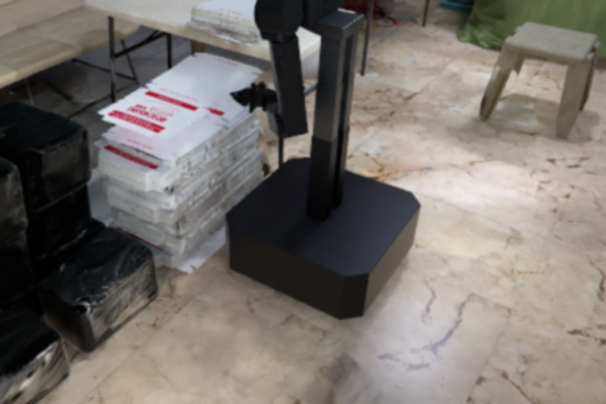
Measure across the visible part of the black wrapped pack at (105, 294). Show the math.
Real span ≈ 31.2 cm
Opposite edges: (72, 254), (127, 321)
Apparent span = √((127 − 72)² + (321 − 254)²) = 87 px
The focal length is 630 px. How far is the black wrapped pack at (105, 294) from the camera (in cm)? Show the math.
Distance from the camera = focal length × real span ÷ apparent span = 630 × 31.2 ÷ 87 = 225.9 cm
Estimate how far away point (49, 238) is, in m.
2.26
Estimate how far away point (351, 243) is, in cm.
229.2
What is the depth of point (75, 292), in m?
2.12
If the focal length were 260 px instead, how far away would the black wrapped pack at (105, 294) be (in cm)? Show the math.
Distance from the camera = focal length × real span ÷ apparent span = 260 × 31.2 ÷ 87 = 93.2 cm
